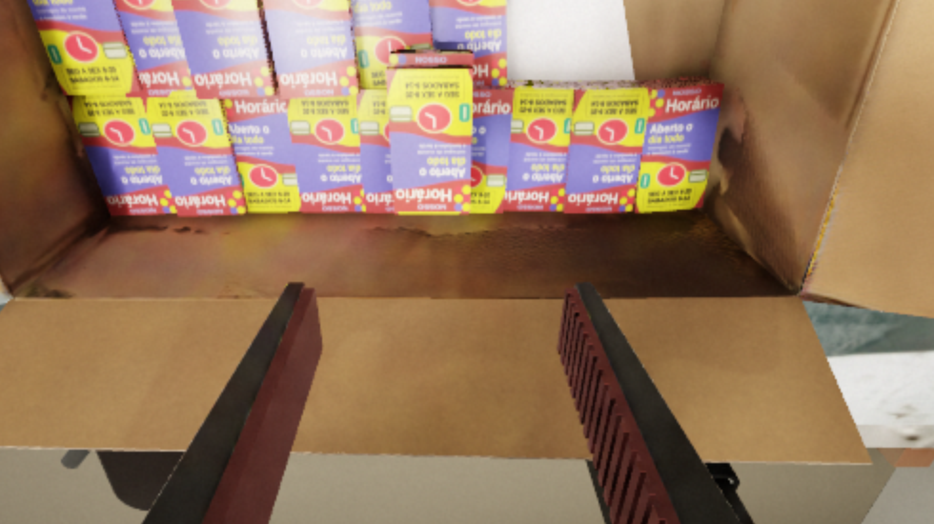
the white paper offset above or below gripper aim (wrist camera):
4.6 cm up
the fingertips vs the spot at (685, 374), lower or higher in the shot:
higher
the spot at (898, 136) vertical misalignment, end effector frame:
2.0 cm up
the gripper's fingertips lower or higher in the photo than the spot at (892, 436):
higher
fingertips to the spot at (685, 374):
12.5 cm to the right, 9.6 cm down, 7.3 cm forward
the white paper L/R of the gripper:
right
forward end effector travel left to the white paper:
24.6 cm
